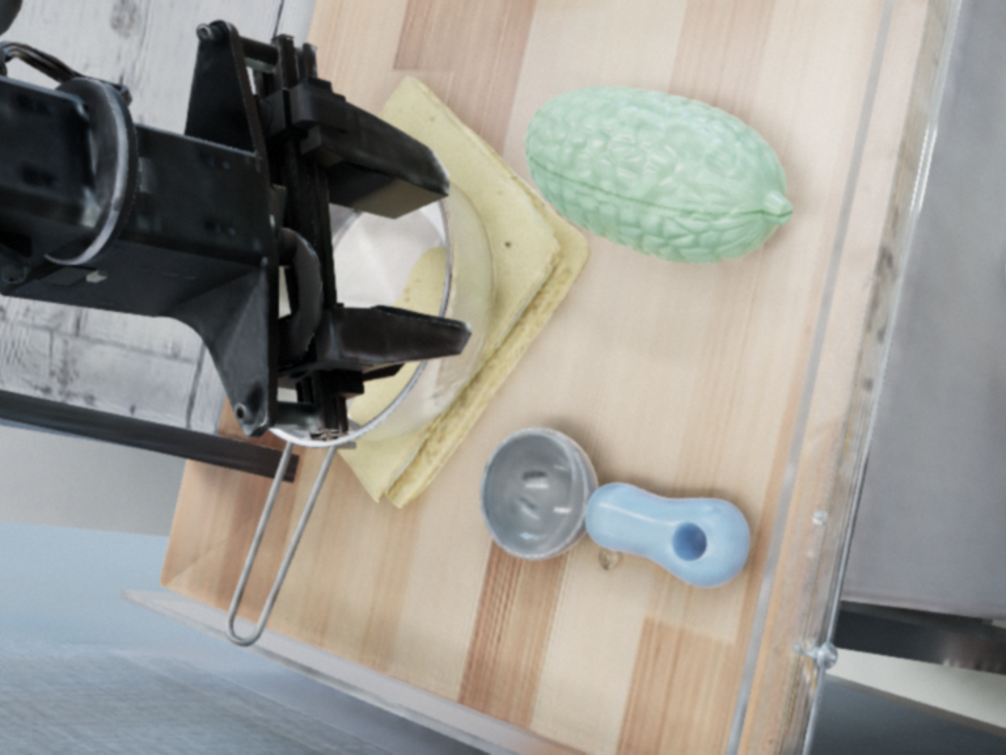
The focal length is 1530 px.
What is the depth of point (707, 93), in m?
0.432
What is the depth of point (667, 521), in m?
0.392
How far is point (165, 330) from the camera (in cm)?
52.2
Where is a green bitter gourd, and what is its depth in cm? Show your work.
Pixel: (666, 148)
Edges: (637, 252), (679, 95)
Span in the image = sqrt((679 - 637)**2 + (252 - 95)**2) = 163 px
Actual span ~ 4.2 cm
Depth = focal length * actual span / span in the image = 1530 * 4.2 / 163 = 39.4 cm
